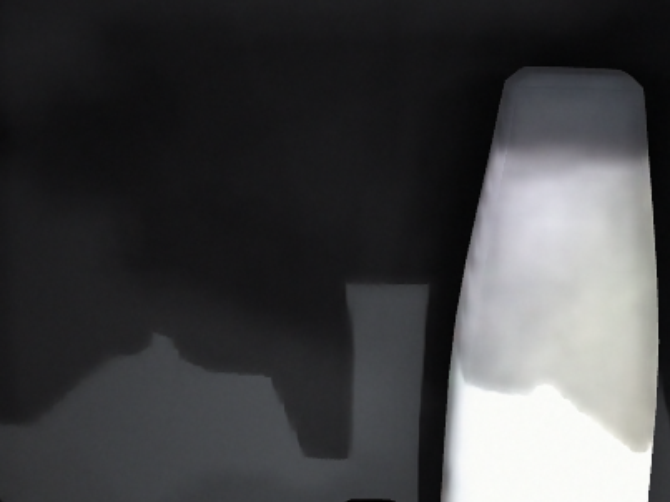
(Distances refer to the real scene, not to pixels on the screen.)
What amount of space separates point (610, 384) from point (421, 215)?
0.038 m

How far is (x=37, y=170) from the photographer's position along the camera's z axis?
185mm

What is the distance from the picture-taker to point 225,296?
189mm

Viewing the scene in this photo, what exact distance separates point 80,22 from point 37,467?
0.222 feet

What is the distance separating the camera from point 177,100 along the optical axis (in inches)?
7.21

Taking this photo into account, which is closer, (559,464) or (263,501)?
(559,464)

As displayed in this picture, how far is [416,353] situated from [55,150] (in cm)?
6.1

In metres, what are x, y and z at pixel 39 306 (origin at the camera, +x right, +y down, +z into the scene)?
(-0.044, 0.008, 0.190)

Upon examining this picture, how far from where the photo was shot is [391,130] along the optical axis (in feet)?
0.602

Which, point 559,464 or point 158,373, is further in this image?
point 158,373

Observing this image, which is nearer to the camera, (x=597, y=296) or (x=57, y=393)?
(x=597, y=296)

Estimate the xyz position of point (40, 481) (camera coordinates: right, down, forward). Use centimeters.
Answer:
(-4.5, 3.5, 19.6)

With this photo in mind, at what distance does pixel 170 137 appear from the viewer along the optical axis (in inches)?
7.25

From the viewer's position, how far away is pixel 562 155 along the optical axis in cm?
16.4

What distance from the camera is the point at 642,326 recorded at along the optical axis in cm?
16.7

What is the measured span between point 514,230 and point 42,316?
7.2 centimetres

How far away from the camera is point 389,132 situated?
0.602 ft
